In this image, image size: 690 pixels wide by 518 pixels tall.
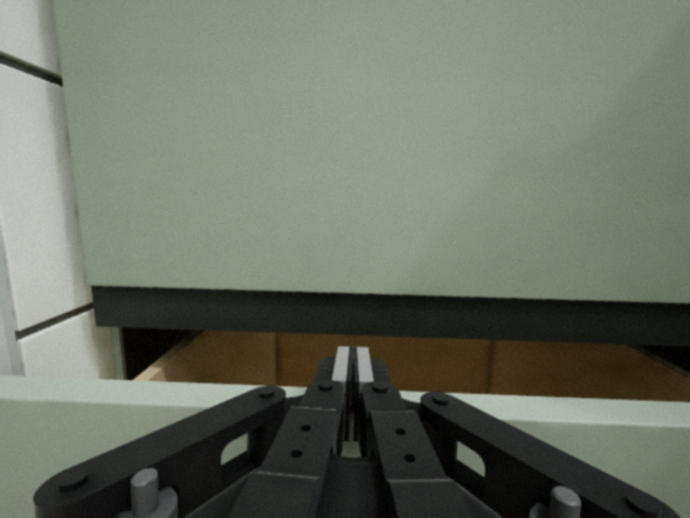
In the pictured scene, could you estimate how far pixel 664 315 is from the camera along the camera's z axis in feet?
0.692

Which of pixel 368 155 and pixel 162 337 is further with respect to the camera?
pixel 162 337

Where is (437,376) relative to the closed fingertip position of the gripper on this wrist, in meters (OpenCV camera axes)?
(0.159, 0.156, 0.448)

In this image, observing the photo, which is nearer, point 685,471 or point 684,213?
point 685,471

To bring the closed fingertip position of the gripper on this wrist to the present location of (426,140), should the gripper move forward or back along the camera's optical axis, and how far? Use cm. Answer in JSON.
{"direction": "forward", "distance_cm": 4.6}

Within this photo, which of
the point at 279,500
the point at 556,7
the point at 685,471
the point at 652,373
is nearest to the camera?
the point at 279,500

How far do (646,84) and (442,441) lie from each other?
8.63 inches

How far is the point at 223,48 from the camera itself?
0.189m

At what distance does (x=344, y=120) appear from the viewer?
0.634ft

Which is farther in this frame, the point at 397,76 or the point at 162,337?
the point at 162,337

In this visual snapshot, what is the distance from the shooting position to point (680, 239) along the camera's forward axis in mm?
198

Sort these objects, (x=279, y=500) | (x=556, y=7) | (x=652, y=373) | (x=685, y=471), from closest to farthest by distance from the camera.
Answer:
(x=279, y=500)
(x=685, y=471)
(x=556, y=7)
(x=652, y=373)

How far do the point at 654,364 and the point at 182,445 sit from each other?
34.4 centimetres

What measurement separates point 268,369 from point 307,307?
37.9 cm

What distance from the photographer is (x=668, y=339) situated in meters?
0.213

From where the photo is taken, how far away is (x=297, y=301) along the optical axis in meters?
0.218

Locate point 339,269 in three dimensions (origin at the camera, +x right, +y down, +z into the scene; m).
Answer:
(-0.004, 0.006, 0.209)

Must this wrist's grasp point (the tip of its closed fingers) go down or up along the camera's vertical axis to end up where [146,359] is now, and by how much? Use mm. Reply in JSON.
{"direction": "down", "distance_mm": 32}

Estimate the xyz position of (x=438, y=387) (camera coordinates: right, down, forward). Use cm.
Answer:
(16.6, 22.9, 59.9)

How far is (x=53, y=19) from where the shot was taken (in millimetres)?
204

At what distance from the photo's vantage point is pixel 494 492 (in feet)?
0.273

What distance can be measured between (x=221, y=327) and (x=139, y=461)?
0.503 ft

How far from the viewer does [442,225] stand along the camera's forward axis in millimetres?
202

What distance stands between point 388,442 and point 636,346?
12.96 inches

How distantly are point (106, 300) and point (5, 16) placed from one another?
0.532 feet

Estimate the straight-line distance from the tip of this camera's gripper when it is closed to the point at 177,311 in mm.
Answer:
137

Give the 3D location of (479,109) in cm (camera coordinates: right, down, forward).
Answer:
(7.5, -8.4, 19.0)
